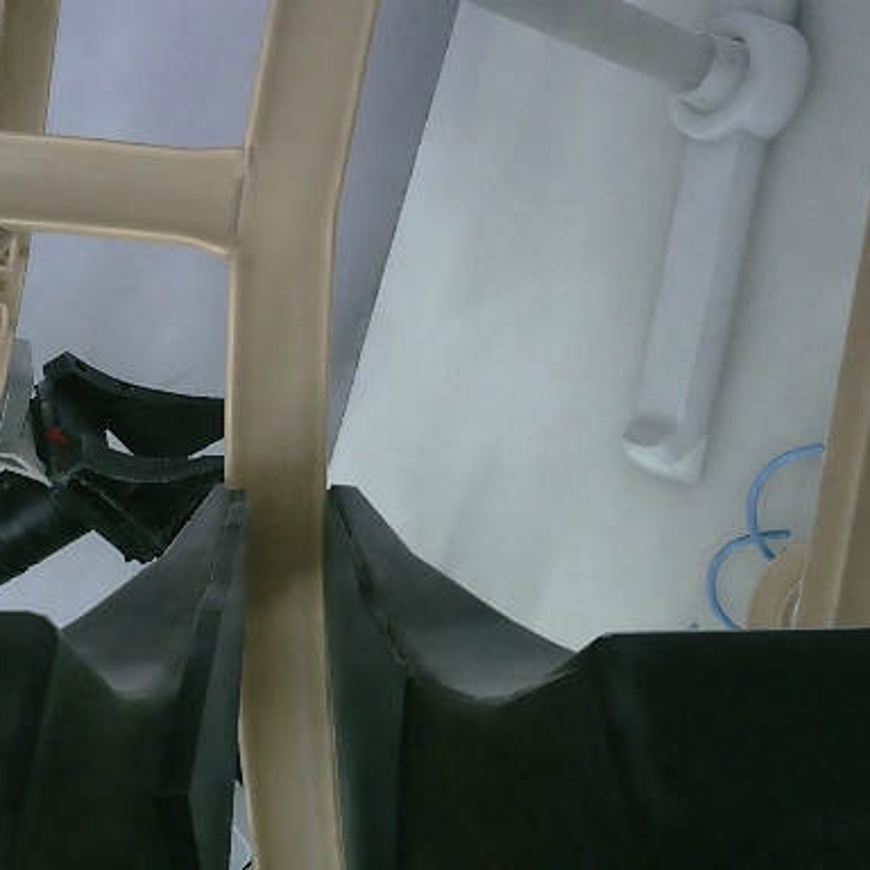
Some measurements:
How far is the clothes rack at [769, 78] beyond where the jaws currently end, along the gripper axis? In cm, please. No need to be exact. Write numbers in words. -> Twenty-nine centimetres.
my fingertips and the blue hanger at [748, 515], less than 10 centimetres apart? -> No.
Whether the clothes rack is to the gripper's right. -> Yes.
